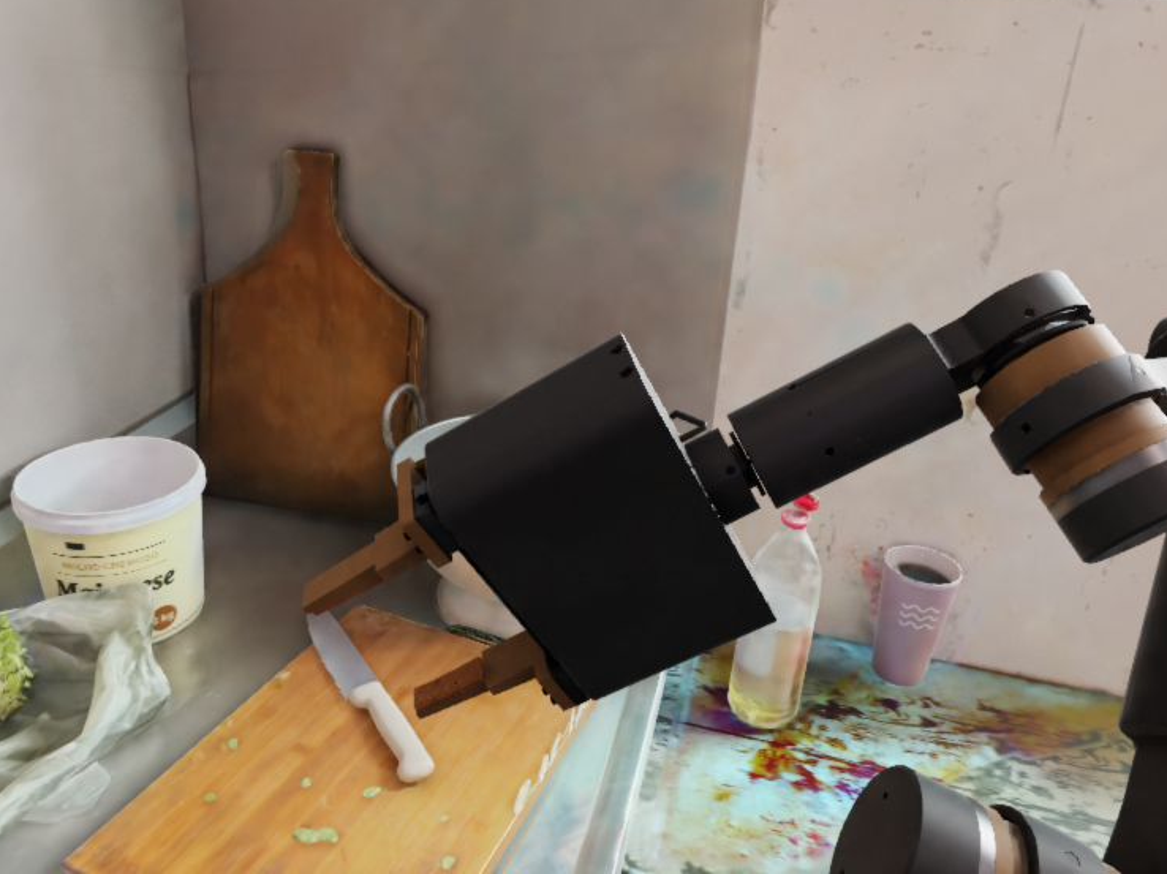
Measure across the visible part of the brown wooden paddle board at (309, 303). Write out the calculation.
Actual size ≈ 46.8 cm
Endpoints: (296, 511), (319, 151)
Size in the image = √((319 - 296)² + (511 - 151)²) = 361 px
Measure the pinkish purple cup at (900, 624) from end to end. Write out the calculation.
Actual size ≈ 16.8 cm
Endpoints: (880, 679), (929, 548)
Size in the image = √((929 - 880)² + (679 - 548)²) = 140 px
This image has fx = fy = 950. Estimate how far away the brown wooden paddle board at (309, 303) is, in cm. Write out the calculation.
Depth = focal length · actual size / size in the image = 950 · 46.8 / 361 = 123.2 cm
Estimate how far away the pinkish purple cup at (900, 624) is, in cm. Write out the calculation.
Depth = focal length · actual size / size in the image = 950 · 16.8 / 140 = 114.0 cm
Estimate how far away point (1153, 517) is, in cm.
30.2
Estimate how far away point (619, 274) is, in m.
1.14
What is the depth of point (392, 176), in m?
1.17
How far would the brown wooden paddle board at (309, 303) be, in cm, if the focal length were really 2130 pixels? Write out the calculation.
Depth = focal length · actual size / size in the image = 2130 · 46.8 / 361 = 276.1 cm
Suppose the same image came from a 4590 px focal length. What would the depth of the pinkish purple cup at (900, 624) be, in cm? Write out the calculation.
Depth = focal length · actual size / size in the image = 4590 · 16.8 / 140 = 550.8 cm
